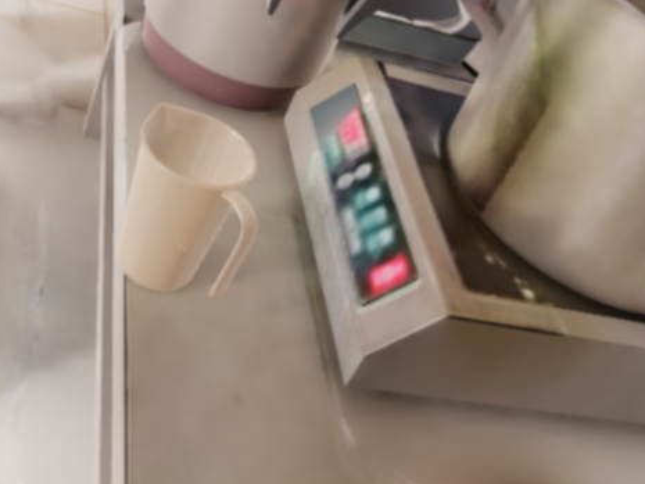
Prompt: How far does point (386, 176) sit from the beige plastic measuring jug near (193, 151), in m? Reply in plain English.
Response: Best guess: 0.173 m.

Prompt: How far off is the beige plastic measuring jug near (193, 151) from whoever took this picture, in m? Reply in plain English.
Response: 0.755 m from the camera.

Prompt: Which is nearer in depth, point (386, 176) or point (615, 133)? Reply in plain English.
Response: Point (615, 133) is in front.

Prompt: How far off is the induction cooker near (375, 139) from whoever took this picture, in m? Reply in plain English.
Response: 0.855 m, roughly.

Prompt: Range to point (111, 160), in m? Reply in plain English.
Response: It's 1.283 m away.

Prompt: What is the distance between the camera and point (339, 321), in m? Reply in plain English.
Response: Point (339, 321) sits about 0.764 m away.

